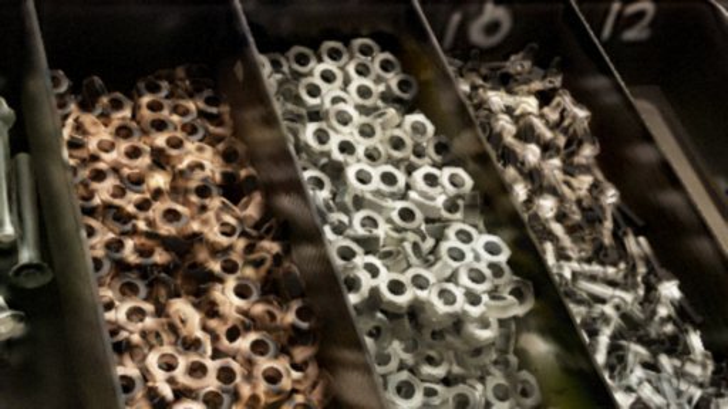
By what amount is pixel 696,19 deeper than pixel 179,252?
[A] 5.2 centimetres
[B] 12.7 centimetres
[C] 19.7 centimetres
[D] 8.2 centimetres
[D]
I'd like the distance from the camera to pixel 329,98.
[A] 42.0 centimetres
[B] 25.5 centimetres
[B]
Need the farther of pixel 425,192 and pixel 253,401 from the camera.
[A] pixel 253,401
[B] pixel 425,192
[B]
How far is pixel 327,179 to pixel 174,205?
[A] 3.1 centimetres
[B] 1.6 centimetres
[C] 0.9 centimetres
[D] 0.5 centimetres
[A]
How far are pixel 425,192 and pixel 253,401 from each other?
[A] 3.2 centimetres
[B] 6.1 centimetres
[B]
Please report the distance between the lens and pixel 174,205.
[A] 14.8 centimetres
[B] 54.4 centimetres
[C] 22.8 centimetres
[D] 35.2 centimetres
[C]
